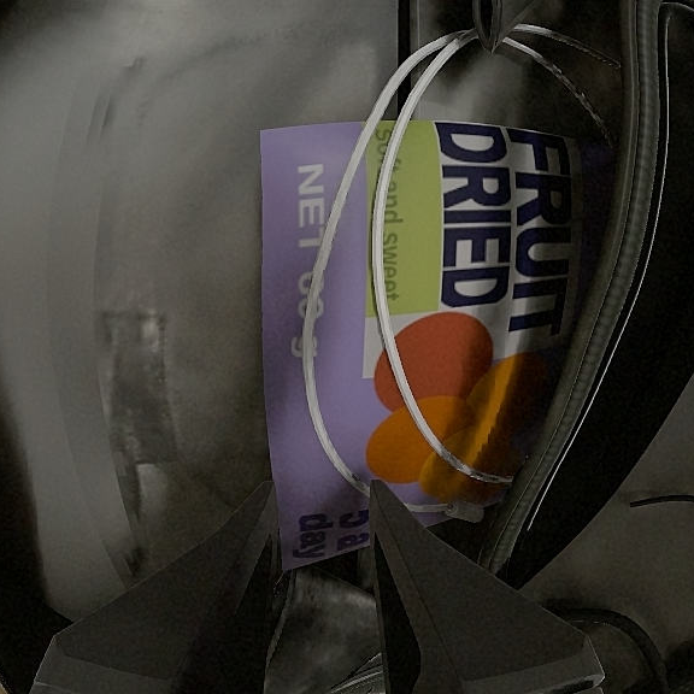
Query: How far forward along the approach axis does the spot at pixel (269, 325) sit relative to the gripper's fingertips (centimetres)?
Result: 1.5 cm
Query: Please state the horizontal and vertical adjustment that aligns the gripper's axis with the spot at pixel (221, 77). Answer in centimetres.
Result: left 2.9 cm and up 11.4 cm
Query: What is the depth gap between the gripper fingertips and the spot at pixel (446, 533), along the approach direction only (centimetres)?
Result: 4.6 cm
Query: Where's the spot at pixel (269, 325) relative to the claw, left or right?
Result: left
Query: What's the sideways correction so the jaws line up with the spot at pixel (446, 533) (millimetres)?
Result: right 59 mm
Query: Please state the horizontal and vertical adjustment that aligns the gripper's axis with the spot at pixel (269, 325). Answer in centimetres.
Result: left 1.4 cm and up 4.5 cm
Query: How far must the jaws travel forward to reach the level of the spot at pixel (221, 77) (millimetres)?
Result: 35 mm
